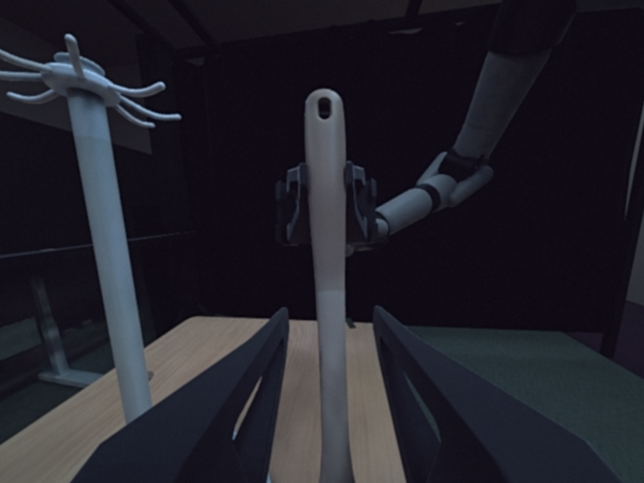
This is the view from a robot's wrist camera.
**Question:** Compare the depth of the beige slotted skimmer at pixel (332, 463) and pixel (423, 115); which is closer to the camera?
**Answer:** The beige slotted skimmer at pixel (332, 463)

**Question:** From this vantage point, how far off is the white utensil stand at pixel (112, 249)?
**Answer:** 16.1 cm

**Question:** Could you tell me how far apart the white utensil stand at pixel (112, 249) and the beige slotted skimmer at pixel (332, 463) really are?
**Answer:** 20.3 cm

